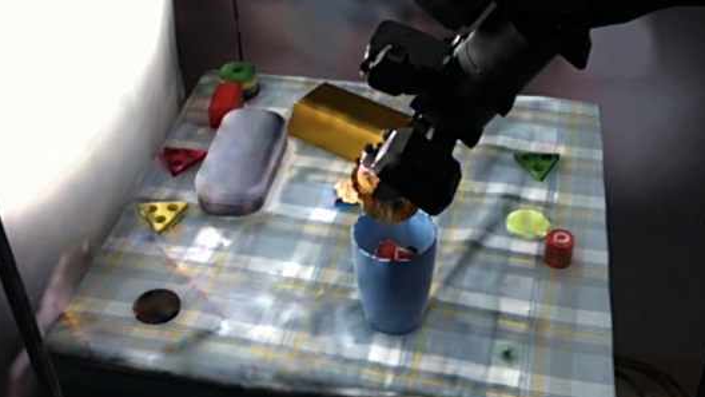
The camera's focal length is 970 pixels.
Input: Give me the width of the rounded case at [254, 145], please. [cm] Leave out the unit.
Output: 7.9
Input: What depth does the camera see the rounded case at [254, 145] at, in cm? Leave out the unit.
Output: 108.7
